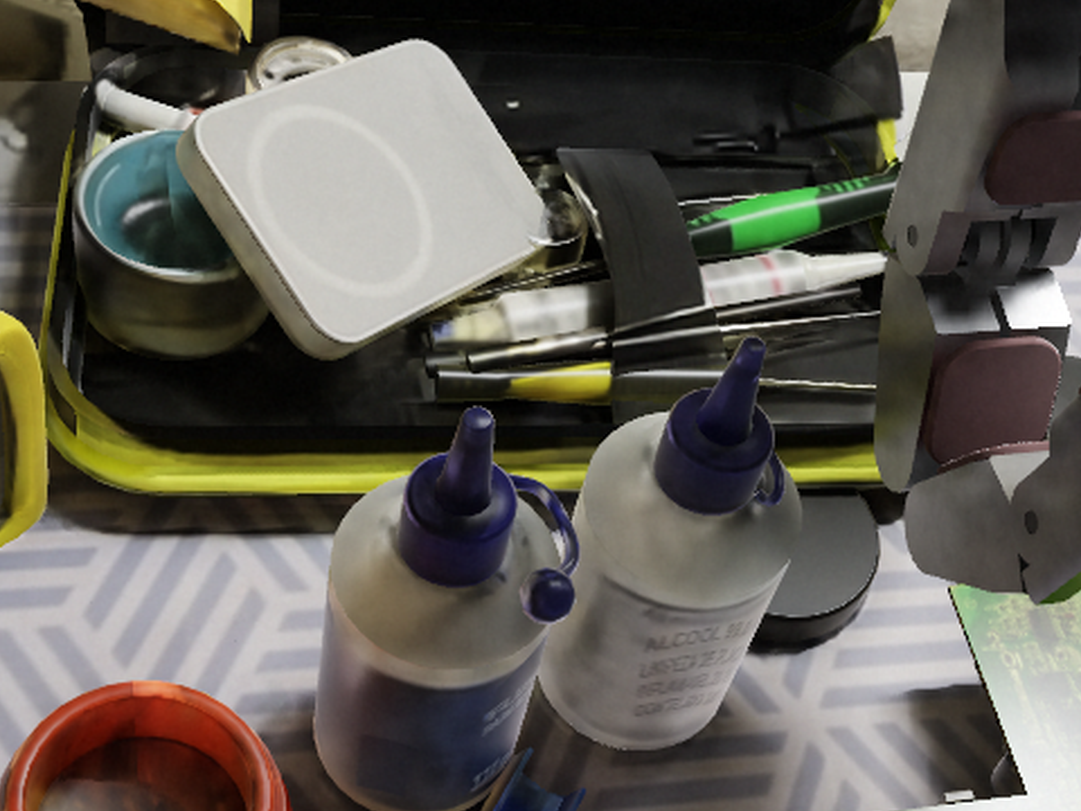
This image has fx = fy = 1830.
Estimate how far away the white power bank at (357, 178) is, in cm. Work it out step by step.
Real size ≈ 7.5 cm
Endpoints: (302, 76), (429, 312)
Size in pixels = √((429 − 302)² + (312 − 76)²) = 268 px
Distance = focal length × real size / size in pixels = 1830 × 7.5 / 268 = 51.2 cm
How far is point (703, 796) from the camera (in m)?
0.473
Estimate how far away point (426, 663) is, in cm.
38.7
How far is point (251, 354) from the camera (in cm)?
52.2
